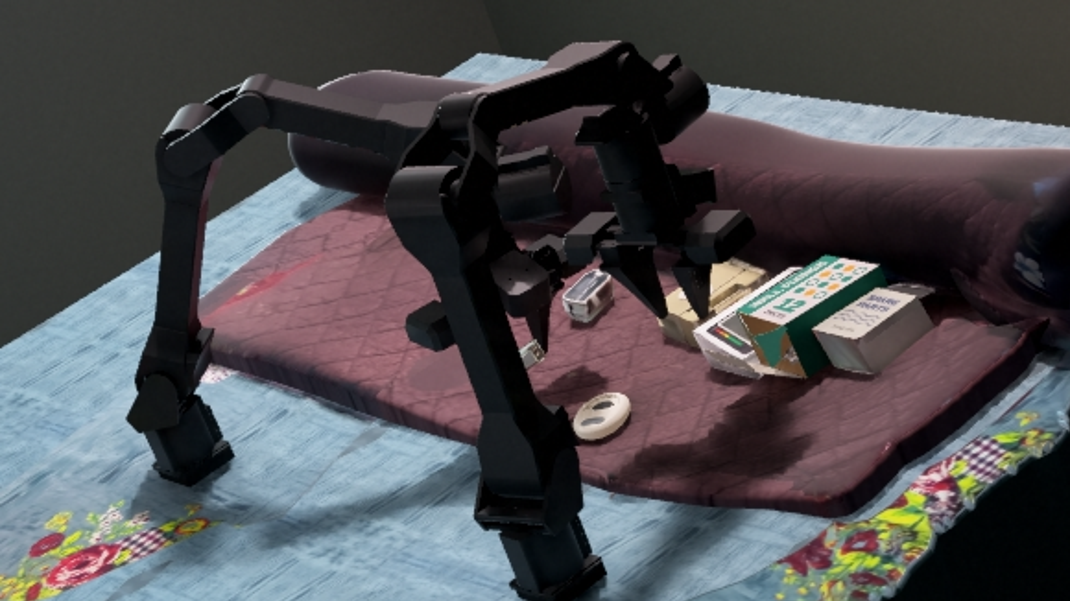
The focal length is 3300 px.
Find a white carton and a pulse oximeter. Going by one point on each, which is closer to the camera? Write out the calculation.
White carton: pixel (880, 329), depth ≈ 306.4 cm
Pulse oximeter: pixel (578, 308), depth ≈ 339.1 cm
Depths: 306.4 < 339.1
Closer: white carton
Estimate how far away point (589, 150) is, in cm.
349.8
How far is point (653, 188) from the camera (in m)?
2.989
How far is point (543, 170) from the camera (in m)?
3.154
